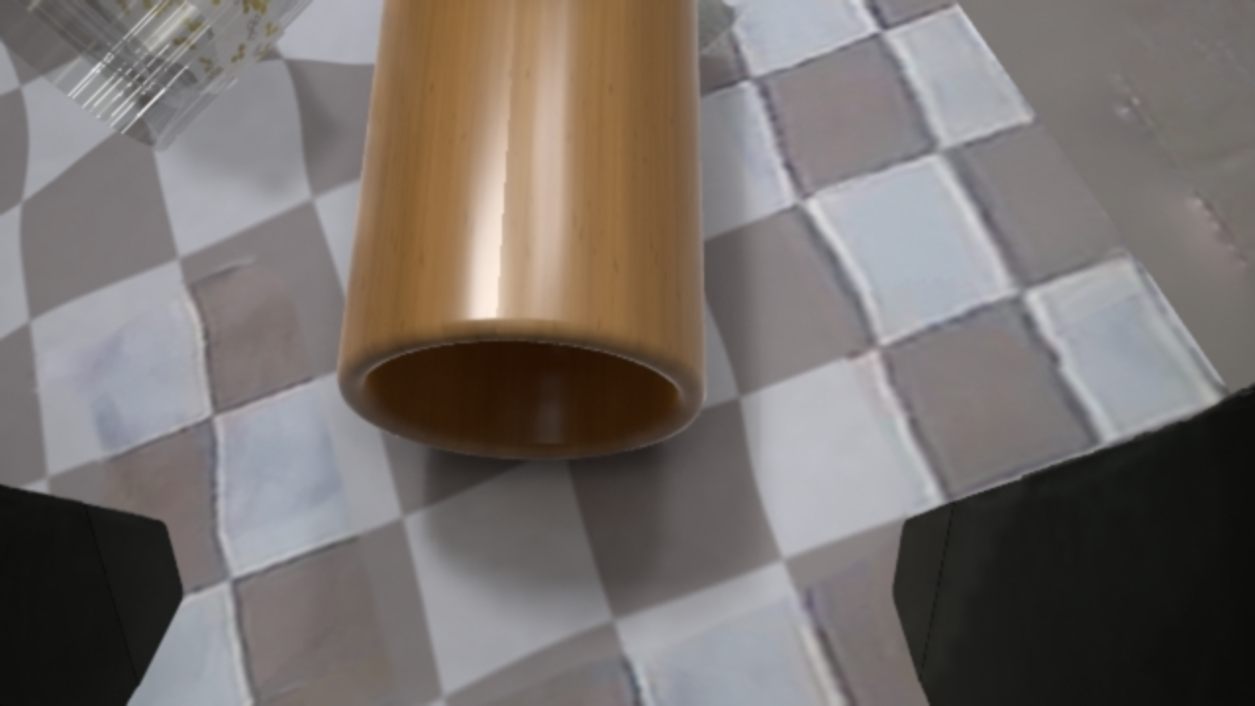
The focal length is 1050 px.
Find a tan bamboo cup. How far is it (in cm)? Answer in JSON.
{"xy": [528, 289], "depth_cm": 17.6}
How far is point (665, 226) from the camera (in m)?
0.195
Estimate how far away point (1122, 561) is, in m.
0.074
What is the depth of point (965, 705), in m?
0.104
